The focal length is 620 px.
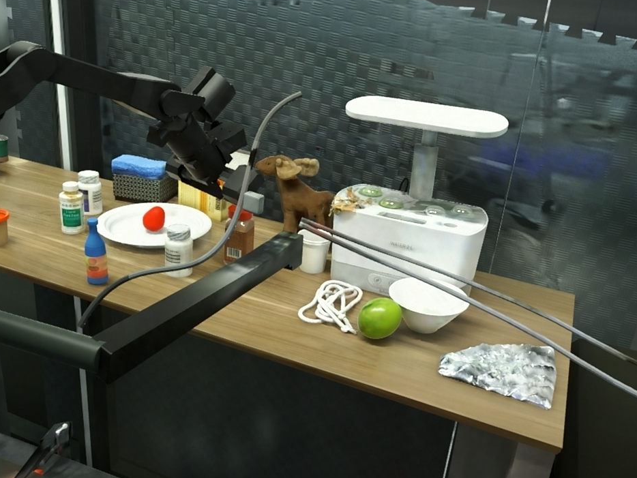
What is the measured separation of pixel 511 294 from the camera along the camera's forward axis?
110.5 cm

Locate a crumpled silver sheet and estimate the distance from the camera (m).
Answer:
[530,369], 0.866 m

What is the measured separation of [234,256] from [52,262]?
0.309 m

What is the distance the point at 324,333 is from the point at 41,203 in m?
0.734

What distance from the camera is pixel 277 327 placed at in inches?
36.84

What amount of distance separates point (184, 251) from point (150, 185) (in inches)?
13.65

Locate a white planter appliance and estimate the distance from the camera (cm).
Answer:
(410, 233), 99.4 cm

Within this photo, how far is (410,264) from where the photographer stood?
1015mm

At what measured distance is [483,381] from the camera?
0.840 metres

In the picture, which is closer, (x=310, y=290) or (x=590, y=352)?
(x=310, y=290)

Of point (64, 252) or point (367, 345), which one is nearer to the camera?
point (367, 345)

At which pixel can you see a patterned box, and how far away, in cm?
(128, 185), 133.9 cm

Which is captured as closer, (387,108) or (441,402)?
(441,402)

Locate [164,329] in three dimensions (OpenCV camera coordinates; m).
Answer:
(-0.120, 0.071, 0.484)

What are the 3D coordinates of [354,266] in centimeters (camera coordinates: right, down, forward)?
(6.1, 4.8, 105.6)

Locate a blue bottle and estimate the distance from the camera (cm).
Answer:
(96,246), 98.0 cm

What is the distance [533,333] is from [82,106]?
126.7 cm

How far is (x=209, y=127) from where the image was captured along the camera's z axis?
1010mm

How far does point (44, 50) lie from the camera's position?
2.346ft

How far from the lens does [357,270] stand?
3.467 ft

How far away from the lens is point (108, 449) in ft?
6.341

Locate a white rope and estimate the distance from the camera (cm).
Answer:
(346, 286), 105.6 cm
